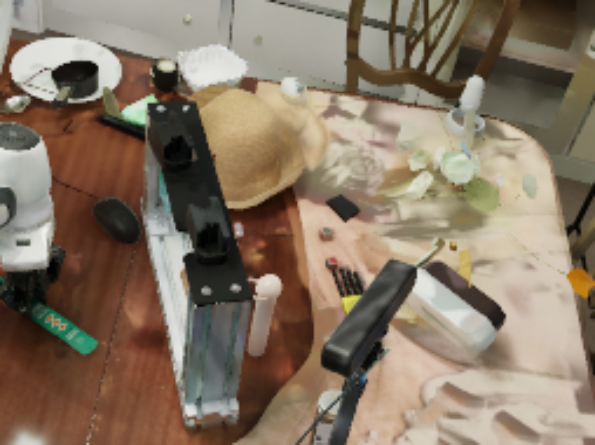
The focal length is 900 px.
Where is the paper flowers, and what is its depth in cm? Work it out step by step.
Pixel: (479, 190)
Opposite edges: (461, 143), (478, 210)
Size in the image = sqrt((478 - 461)^2 + (210 - 143)^2) = 69 px
Real size: about 13.7 cm
Distance = focal length * real size / size in the image = 900 * 13.7 / 69 = 178.7 cm
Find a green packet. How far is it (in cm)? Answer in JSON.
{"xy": [52, 319], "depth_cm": 144.3}
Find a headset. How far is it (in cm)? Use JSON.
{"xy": [436, 296], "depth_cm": 149.0}
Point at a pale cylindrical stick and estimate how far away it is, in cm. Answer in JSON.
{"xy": [268, 286], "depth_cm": 134.3}
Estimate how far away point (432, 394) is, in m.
1.470
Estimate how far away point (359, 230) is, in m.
1.698
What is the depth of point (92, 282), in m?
1.523
